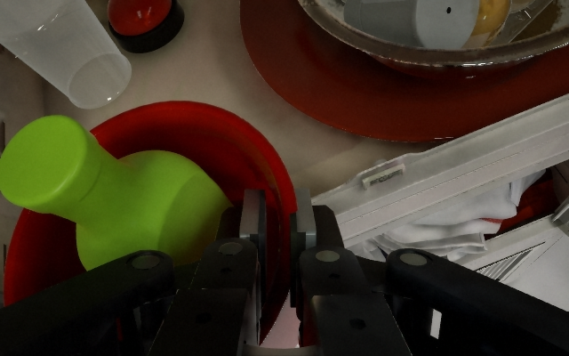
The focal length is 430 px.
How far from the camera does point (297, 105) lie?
27.2 centimetres

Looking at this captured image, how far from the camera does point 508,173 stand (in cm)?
26.0

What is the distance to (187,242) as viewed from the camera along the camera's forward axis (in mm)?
128

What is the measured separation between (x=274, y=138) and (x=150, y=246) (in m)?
0.201

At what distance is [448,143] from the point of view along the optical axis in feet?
0.742

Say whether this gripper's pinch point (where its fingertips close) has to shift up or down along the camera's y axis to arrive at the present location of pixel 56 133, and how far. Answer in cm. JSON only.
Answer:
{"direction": "up", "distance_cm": 2.1}

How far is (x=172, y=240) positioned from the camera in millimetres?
119

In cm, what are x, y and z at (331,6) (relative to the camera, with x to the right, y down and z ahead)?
(3.0, -11.1, 27.8)

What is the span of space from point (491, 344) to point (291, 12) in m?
0.297

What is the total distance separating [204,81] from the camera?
34.4 centimetres

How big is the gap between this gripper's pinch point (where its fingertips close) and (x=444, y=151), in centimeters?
12.7

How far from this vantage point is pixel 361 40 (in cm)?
21.7

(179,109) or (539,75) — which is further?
(539,75)

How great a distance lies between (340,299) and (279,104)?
25.8 centimetres

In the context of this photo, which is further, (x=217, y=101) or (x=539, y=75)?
(x=217, y=101)

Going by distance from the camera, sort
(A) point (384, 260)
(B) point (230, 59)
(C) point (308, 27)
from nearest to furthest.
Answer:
(C) point (308, 27) < (B) point (230, 59) < (A) point (384, 260)

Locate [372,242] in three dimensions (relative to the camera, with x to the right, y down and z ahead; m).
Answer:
(0.098, 0.072, 0.482)

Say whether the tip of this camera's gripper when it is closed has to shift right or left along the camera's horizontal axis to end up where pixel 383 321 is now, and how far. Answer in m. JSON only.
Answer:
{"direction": "right", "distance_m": 0.017}

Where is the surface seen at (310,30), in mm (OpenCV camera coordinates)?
(20, -112, 326)

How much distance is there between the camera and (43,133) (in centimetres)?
9.2

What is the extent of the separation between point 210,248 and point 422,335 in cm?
4.9

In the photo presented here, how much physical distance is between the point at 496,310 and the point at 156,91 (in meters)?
0.325

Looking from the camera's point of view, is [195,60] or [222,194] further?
[195,60]

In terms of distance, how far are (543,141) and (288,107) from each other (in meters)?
0.164

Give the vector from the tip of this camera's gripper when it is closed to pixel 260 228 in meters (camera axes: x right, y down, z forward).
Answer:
(-0.004, 0.001, -0.034)

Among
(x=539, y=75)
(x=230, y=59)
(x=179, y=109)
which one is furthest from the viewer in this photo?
(x=230, y=59)

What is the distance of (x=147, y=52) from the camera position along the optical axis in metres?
0.369
